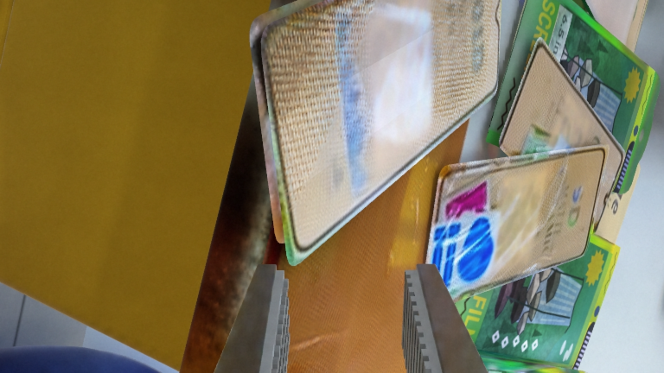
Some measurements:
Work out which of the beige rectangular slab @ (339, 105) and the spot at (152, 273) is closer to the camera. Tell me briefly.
The beige rectangular slab @ (339, 105).
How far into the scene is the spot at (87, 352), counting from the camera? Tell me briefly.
1146 mm.
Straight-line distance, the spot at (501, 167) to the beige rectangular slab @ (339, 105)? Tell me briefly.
149 mm or so.
